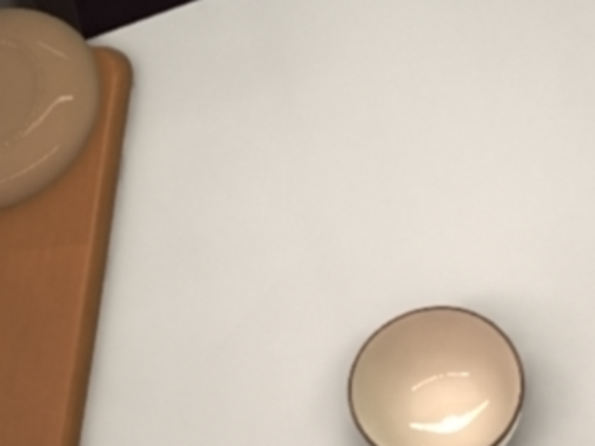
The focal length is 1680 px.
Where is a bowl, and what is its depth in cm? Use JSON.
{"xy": [420, 370], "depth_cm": 115.9}
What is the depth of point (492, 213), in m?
1.211
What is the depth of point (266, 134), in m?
1.275
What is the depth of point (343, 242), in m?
1.225
